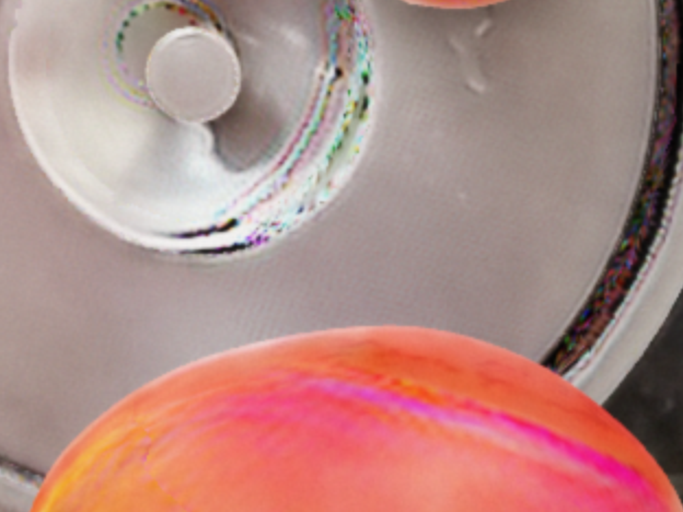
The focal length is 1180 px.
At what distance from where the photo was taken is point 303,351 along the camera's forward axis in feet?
0.353

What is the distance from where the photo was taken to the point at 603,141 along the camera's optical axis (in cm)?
24.2

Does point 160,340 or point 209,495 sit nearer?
point 209,495

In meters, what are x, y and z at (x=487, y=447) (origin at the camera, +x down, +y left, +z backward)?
(0.016, -0.012, -0.095)

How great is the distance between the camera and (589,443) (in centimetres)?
10.1

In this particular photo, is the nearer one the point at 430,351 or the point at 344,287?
the point at 430,351

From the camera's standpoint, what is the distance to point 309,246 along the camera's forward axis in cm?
24.7

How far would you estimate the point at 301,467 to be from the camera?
0.303 ft

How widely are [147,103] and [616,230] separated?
10.4cm

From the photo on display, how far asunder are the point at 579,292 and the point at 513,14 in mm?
60

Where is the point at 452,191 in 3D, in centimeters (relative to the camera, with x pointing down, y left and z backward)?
(-1.3, -2.3, -24.4)

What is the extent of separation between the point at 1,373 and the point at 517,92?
0.124 meters

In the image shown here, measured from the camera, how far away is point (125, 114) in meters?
0.259

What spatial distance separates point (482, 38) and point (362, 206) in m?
0.042

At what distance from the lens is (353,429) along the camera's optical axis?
0.311 feet

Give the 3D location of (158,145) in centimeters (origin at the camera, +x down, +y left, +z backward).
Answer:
(-2.4, 4.0, -26.0)

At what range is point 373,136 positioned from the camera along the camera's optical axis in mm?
242

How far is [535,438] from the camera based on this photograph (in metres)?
0.097

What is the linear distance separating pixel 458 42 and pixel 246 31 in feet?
0.156

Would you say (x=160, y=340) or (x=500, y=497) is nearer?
(x=500, y=497)

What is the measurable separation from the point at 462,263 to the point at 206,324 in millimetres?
56
